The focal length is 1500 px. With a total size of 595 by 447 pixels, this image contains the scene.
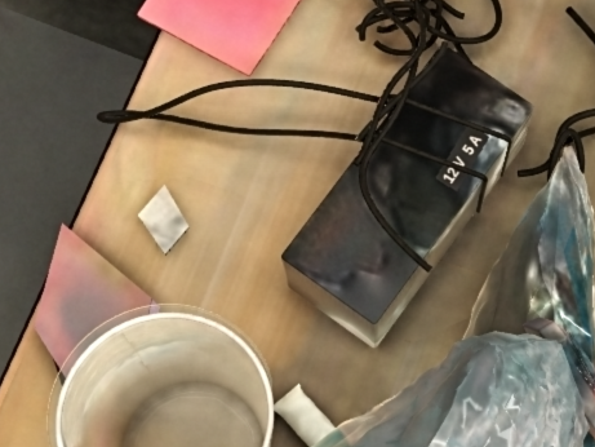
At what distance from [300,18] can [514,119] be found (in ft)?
0.508

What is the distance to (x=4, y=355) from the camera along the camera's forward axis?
1.833 m

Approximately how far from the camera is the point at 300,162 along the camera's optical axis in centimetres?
84.6

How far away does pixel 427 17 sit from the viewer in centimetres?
83.8

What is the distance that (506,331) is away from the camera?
722mm

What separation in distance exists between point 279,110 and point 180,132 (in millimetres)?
57

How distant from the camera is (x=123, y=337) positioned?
2.338 ft

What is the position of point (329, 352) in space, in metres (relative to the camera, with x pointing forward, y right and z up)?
(0.813, 0.017, -0.070)

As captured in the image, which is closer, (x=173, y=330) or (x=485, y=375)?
(x=485, y=375)

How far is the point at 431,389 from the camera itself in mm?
653

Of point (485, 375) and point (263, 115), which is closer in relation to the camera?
point (485, 375)

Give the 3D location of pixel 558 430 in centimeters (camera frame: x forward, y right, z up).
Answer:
(65.8, 11.6, -9.2)

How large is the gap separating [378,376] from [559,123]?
0.179 metres

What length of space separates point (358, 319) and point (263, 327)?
0.068m

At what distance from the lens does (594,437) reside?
2.254 ft

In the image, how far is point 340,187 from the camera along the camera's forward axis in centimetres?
77.9

